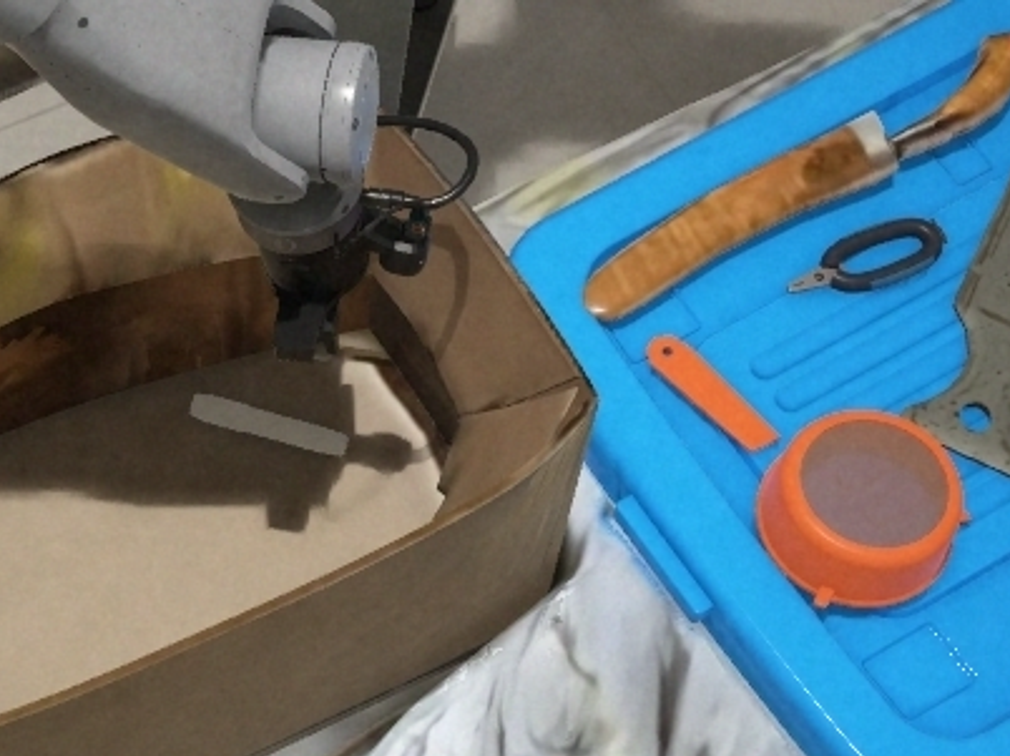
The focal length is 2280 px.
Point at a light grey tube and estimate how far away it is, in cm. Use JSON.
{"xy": [280, 425], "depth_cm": 166.1}
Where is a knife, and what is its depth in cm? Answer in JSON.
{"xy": [672, 262], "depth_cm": 157.7}
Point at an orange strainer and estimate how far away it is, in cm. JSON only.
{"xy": [855, 518], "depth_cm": 145.8}
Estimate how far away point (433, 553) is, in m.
1.380
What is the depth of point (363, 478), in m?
1.672
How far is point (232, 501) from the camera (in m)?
1.661
